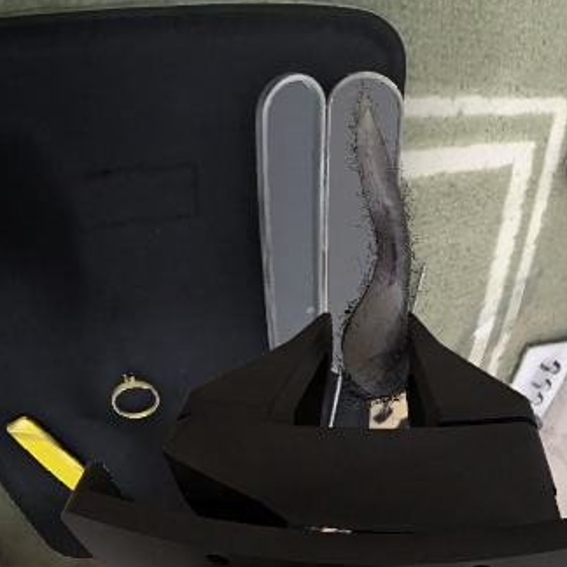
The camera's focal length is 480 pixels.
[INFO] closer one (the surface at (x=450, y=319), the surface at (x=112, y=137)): surface at (x=112, y=137)
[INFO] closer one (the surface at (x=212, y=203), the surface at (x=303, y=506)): surface at (x=303, y=506)
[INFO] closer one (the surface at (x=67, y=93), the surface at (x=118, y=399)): surface at (x=67, y=93)
